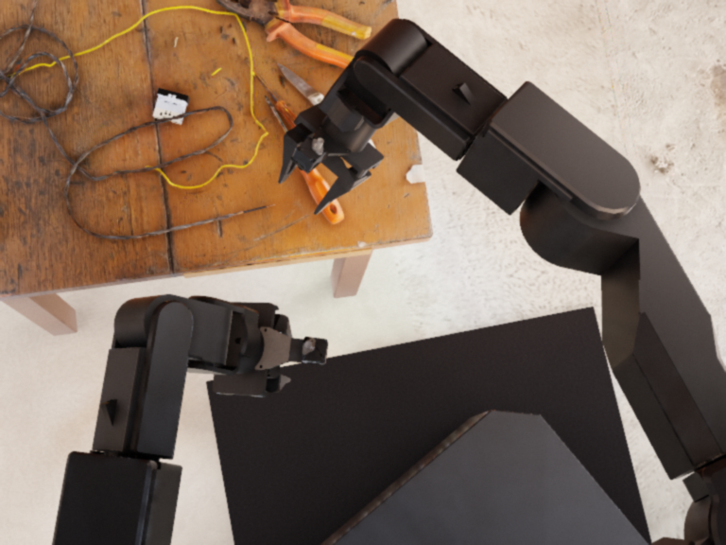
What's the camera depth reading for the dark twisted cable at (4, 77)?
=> The camera is 1.36 meters from the dark twisted cable at (4, 77).
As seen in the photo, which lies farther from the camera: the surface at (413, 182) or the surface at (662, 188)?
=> I'd go with the surface at (662, 188).
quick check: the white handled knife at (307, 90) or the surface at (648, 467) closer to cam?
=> Going with the white handled knife at (307, 90).
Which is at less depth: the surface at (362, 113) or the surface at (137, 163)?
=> The nearer one is the surface at (362, 113).
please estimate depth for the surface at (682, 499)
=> Around 2.06 meters.
